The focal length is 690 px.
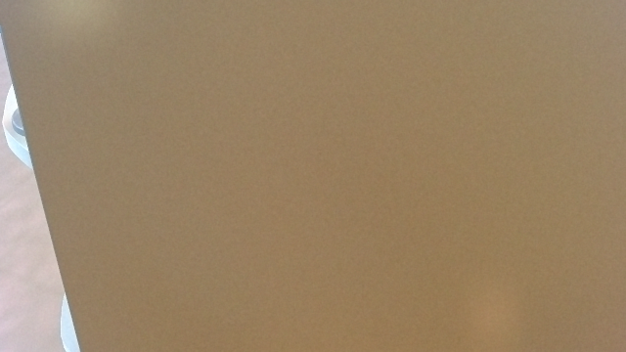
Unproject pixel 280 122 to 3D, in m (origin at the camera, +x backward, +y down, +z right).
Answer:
(-0.339, -0.026, -0.016)

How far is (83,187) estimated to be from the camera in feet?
1.427

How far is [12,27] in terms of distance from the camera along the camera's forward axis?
14.83 inches

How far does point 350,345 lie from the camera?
418mm

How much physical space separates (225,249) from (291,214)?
6.3 centimetres

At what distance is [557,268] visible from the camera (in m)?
0.322

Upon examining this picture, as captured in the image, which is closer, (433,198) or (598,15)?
(598,15)

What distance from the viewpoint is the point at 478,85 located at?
0.284 metres

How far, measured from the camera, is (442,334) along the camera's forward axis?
380 mm

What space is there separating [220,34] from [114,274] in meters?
0.228

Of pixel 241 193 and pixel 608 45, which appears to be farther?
pixel 241 193

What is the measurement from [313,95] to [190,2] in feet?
0.235

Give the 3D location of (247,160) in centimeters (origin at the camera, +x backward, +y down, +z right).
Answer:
(-36.3, -0.8, -3.4)

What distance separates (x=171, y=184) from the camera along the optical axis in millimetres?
399

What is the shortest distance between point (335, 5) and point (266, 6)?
33 mm

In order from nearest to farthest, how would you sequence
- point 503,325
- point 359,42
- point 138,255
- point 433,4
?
point 433,4
point 359,42
point 503,325
point 138,255

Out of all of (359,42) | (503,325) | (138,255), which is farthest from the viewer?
(138,255)

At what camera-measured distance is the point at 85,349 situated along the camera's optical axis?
56.3 centimetres

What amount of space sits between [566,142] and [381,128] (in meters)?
0.081

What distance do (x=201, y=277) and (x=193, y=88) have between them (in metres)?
0.143

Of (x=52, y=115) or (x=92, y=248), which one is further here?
(x=92, y=248)

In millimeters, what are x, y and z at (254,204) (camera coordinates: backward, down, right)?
(-380, 16, -32)

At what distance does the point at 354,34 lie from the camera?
11.56 inches
